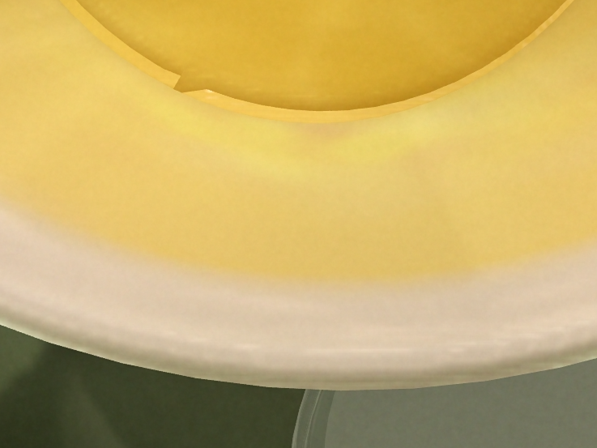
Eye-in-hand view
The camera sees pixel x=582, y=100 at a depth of 6 centimeters.
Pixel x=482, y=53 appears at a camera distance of 8 centimeters.
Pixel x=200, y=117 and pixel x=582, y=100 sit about 4 centimeters from each other.
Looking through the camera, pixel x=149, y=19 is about 8 centimeters away.
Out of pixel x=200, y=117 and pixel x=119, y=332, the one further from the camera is pixel x=200, y=117.
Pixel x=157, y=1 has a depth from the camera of 8 centimeters.
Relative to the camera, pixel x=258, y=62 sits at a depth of 8 centimeters.
